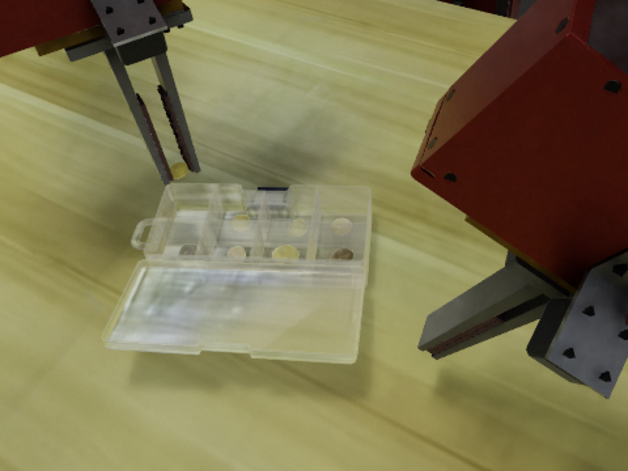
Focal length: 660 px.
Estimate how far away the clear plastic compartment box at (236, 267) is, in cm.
40.5
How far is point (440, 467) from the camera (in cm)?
33.9
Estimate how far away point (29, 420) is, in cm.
37.4
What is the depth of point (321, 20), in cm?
61.4
